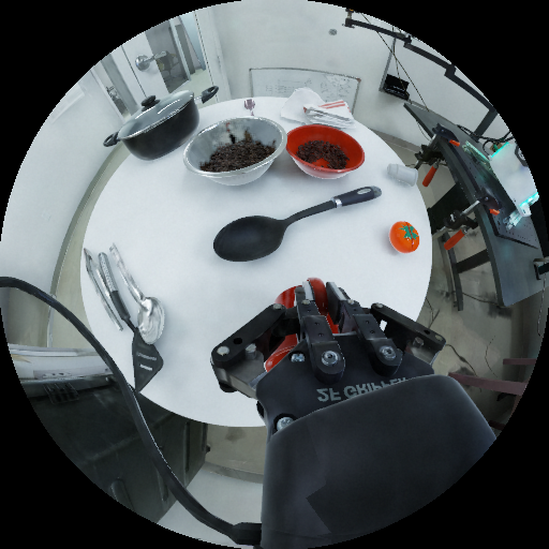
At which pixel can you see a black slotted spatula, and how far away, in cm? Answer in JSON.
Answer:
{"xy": [141, 380], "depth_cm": 21.2}

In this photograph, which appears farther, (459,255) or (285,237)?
(459,255)

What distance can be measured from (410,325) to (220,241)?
25.7cm

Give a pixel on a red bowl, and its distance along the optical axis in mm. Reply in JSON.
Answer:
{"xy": [345, 139], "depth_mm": 322}

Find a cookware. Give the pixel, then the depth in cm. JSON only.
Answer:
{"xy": [144, 118], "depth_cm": 28.0}

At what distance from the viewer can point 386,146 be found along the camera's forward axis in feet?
1.239

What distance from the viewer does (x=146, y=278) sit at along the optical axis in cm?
30.3

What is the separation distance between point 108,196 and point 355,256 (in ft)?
2.159

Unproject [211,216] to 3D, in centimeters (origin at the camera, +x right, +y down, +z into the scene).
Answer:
(-11.6, -10.8, 32.9)

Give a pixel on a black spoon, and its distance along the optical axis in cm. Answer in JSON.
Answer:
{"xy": [239, 232], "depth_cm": 29.5}

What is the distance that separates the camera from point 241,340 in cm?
8.9

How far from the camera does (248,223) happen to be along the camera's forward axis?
0.975 feet

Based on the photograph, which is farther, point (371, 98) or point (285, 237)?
point (371, 98)

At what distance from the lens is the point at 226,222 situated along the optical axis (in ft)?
1.061

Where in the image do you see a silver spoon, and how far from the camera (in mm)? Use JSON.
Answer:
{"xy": [146, 322], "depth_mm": 276}

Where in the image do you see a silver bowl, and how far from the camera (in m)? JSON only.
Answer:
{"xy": [239, 128], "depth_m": 0.329}

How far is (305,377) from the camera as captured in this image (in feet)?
0.219

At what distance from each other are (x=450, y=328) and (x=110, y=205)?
1.876 metres

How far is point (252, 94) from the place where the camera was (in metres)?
1.133

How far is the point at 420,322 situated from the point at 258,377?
4.250 feet

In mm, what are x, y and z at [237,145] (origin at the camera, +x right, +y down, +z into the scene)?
(-83, -291, 355)

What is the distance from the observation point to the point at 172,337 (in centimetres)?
27.4

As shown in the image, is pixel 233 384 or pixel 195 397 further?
pixel 195 397
